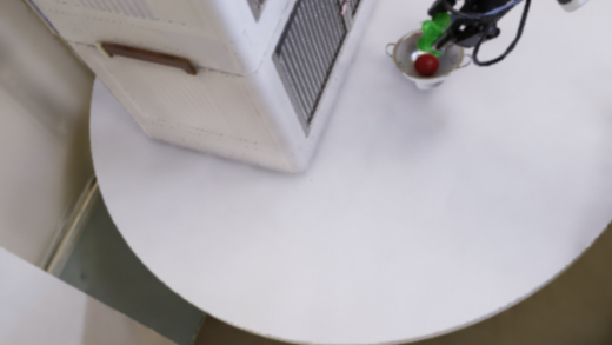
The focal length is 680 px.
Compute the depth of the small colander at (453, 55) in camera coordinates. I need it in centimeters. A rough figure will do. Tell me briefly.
102cm or so.
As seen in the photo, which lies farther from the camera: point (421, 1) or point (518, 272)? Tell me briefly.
Point (421, 1) is the more distant one.
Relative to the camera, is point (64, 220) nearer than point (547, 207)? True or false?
false
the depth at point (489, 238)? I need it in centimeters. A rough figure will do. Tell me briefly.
Somewhere near 93cm.
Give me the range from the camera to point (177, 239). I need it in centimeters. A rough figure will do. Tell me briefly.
Somewhere near 103cm.
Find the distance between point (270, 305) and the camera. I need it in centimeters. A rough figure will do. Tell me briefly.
Depth: 95cm.
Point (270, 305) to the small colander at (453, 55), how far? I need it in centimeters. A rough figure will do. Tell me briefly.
It's about 45cm.
